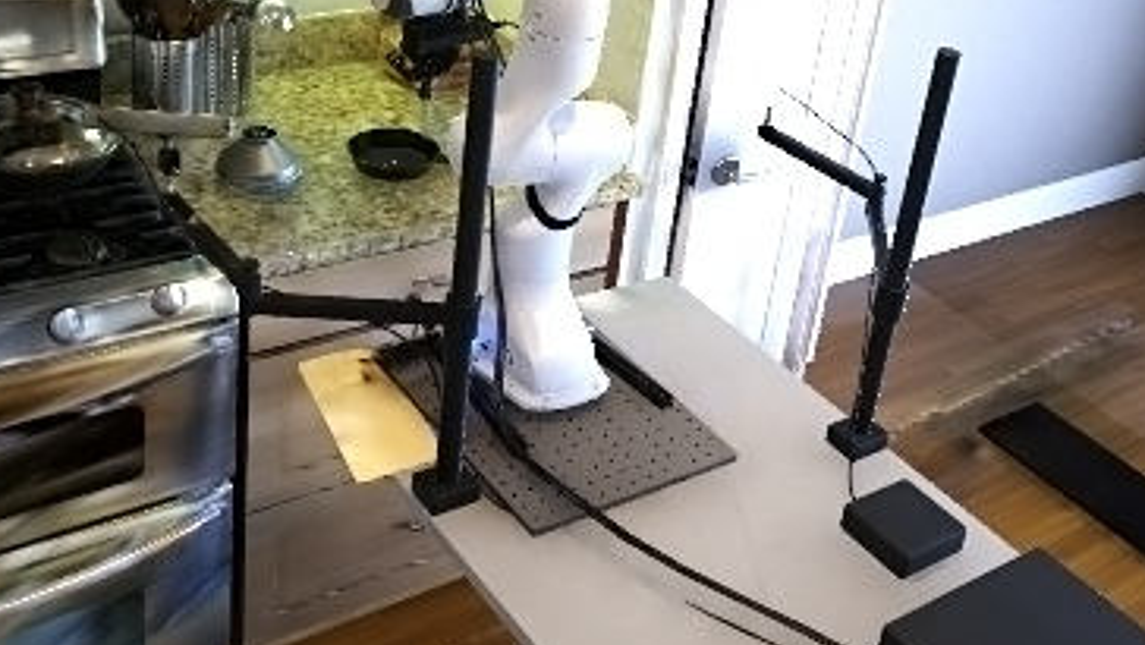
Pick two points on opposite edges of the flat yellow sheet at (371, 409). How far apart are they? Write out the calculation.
Actual span ~ 11.6 cm
Edge pixels: (330, 430), (402, 394)
Span in the image = sqrt((402 - 330)**2 + (430 - 394)**2) = 80 px
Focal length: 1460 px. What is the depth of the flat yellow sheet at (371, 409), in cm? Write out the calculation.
Depth = focal length * actual span / span in the image = 1460 * 11.6 / 80 = 211.7 cm
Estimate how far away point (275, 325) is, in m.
2.260
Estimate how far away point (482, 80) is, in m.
1.601
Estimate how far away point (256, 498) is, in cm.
238.5
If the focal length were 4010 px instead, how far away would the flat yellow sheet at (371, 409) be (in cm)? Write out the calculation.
Depth = focal length * actual span / span in the image = 4010 * 11.6 / 80 = 581.5 cm
